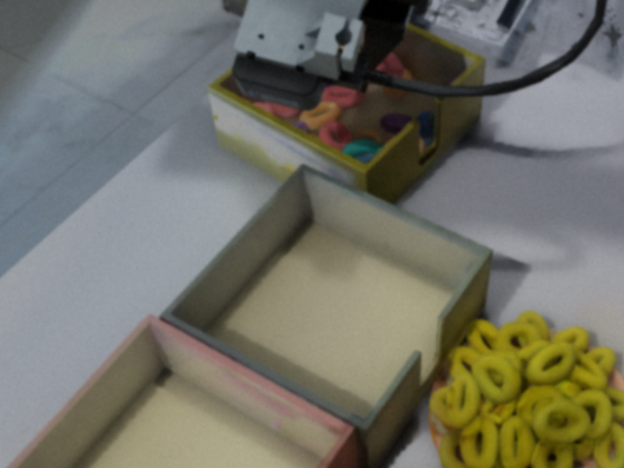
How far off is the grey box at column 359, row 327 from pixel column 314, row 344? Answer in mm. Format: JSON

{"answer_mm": 25}

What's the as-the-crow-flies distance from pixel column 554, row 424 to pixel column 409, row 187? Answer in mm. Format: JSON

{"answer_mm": 179}

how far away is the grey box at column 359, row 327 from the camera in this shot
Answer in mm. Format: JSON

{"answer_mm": 480}

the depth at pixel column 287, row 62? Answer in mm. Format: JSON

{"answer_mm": 442}

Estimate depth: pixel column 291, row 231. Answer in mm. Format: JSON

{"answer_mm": 520}

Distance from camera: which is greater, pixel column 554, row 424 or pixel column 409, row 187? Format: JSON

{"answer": "pixel column 409, row 187"}

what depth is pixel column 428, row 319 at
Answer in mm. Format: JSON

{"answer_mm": 480}

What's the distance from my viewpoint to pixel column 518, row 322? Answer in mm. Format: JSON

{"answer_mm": 460}

